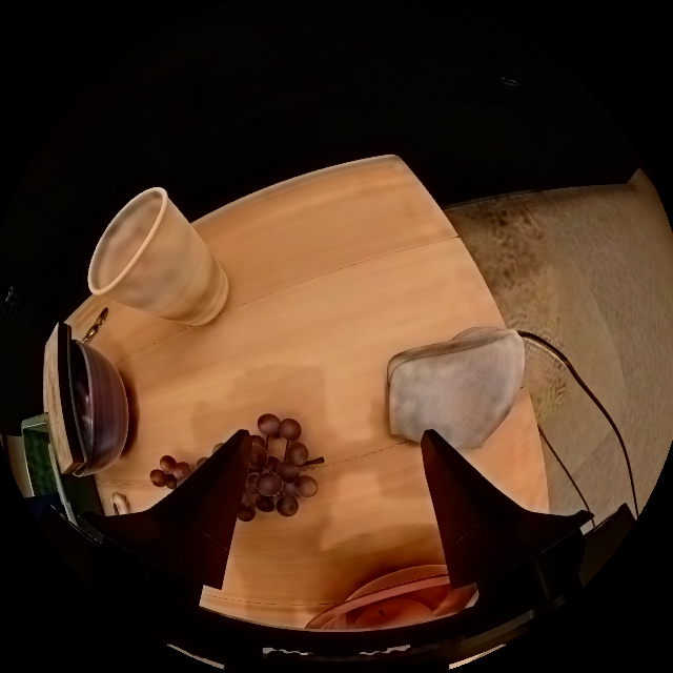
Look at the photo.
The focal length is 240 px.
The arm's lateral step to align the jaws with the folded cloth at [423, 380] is 2.3 inches right.
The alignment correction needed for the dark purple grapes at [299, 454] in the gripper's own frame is 1.0 inches left and 2.0 inches down.
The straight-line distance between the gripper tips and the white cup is 5.5 inches.
